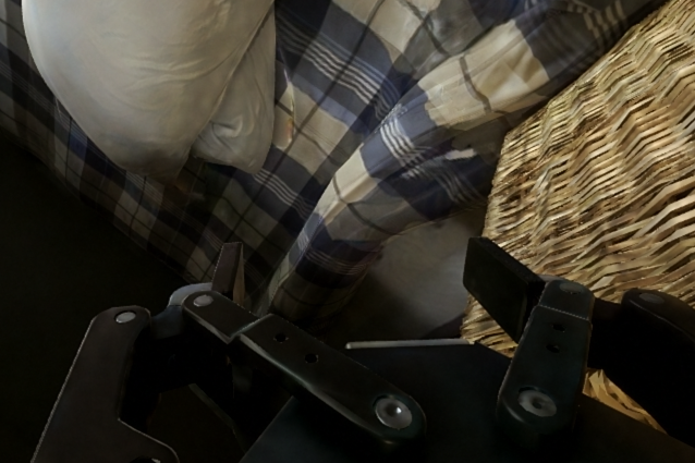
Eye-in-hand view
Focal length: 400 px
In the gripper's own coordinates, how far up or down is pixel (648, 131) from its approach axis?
up by 0.6 inches

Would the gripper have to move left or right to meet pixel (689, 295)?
right

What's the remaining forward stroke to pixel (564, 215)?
roughly 8.1 inches

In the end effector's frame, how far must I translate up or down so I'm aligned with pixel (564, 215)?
down by 2.7 inches

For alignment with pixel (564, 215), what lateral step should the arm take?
right by 10.3 inches

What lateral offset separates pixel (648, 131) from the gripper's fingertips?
right by 12.4 inches

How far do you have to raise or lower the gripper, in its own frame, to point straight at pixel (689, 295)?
down by 2.2 inches

